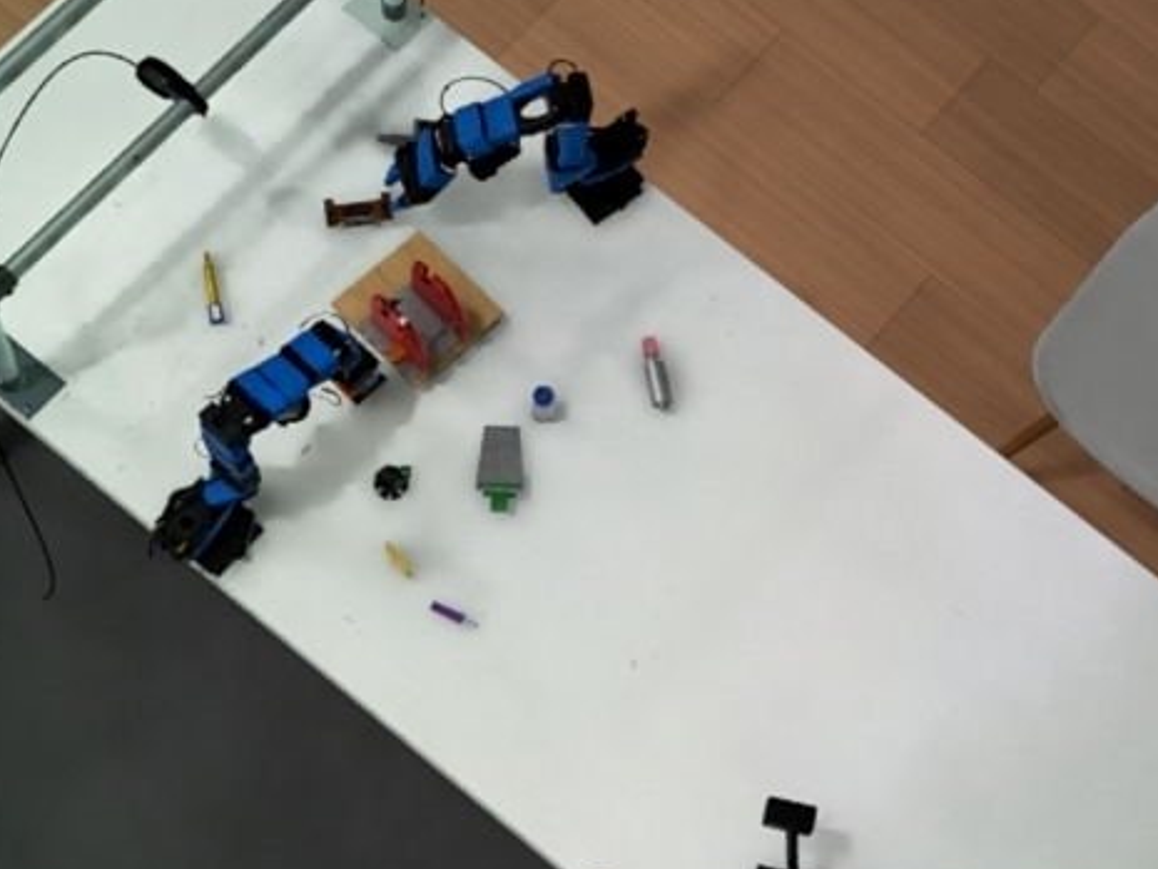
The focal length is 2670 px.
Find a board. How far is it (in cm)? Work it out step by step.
Position in the image: (464, 290)
Edge pixels: (376, 266), (462, 353)
Size in pixels = √((462 - 376)² + (353 - 266)²) = 122 px
Real size ≈ 15.3 cm
Distance from the camera = focal length · real size / size in pixels = 2670 · 15.3 / 122 = 334.8 cm
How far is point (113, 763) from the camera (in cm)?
373.9
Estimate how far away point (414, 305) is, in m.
3.212
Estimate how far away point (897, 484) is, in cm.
324.1
